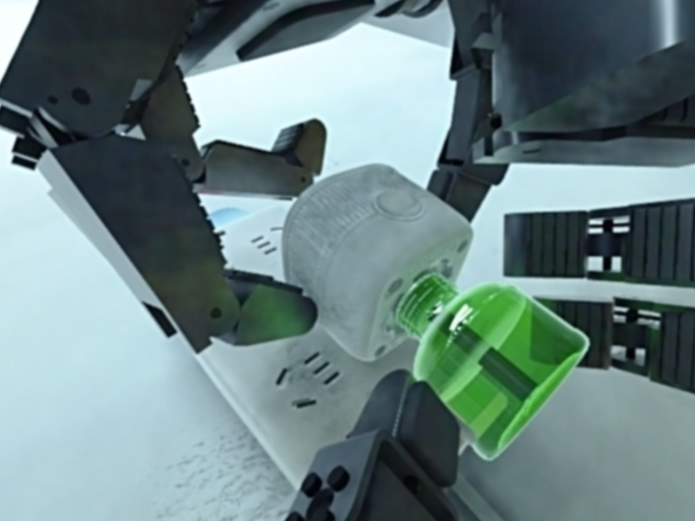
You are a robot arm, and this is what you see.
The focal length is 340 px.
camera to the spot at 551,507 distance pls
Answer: 127 millimetres
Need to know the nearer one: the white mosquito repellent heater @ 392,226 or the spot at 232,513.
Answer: the white mosquito repellent heater @ 392,226
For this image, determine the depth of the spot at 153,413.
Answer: 173 millimetres
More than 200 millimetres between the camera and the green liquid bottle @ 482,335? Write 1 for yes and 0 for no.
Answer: 0
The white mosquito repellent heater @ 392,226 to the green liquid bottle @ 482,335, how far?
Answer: 39 millimetres
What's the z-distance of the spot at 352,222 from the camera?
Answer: 102 millimetres
